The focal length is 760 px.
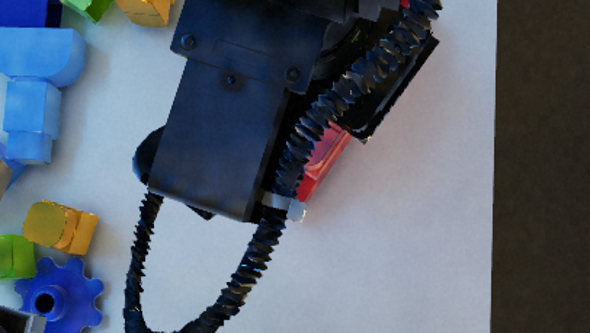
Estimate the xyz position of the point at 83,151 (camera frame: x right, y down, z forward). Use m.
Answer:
(-0.163, -0.011, 0.585)

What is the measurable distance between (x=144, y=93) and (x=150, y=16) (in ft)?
0.20

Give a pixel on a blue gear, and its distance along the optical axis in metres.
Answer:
(76, 304), 0.554 metres

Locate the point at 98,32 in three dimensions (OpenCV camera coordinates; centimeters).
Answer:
(-15.6, -10.6, 59.9)

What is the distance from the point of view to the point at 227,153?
25.9 centimetres

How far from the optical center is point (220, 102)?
0.26m

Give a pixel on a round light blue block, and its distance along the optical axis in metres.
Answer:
[39, 63], 0.565 metres

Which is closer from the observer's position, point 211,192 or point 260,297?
point 211,192

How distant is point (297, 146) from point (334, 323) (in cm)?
32.9

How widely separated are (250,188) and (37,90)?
14.03 inches

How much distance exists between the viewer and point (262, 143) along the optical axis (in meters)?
0.26

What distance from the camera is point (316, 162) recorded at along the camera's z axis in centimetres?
49.6

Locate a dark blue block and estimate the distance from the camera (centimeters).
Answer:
(6, 2), 57.4 centimeters

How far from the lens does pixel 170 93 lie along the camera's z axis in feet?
1.93

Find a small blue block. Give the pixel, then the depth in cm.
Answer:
(21, 119), 55.9 cm

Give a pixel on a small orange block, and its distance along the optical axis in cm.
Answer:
[57,218], 51.9 cm

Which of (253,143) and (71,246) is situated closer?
(253,143)

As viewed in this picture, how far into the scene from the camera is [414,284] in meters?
0.56

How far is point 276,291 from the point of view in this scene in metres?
0.56

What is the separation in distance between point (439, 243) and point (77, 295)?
0.880 feet

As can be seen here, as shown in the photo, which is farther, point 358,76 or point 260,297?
point 260,297

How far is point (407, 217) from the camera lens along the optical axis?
56.4cm
